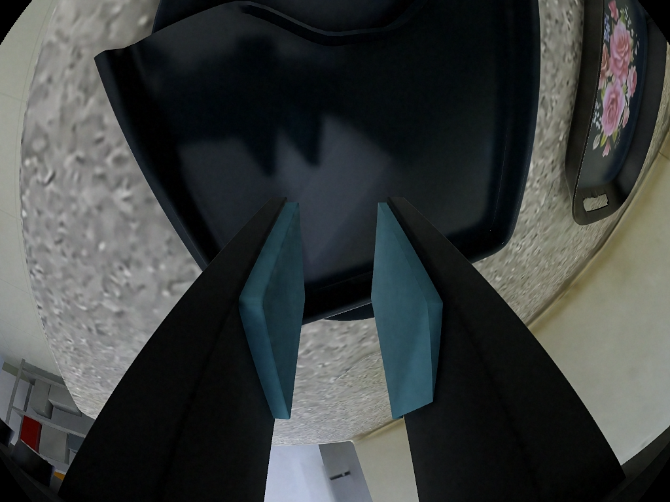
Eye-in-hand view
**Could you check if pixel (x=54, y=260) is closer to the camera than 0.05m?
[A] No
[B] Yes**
A

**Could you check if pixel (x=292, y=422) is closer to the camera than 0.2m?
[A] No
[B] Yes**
A

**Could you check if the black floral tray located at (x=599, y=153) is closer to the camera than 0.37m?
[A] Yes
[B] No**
A

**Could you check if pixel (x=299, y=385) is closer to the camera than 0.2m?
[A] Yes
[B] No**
B

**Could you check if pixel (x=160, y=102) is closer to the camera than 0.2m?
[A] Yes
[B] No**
A

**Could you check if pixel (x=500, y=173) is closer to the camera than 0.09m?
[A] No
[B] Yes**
A

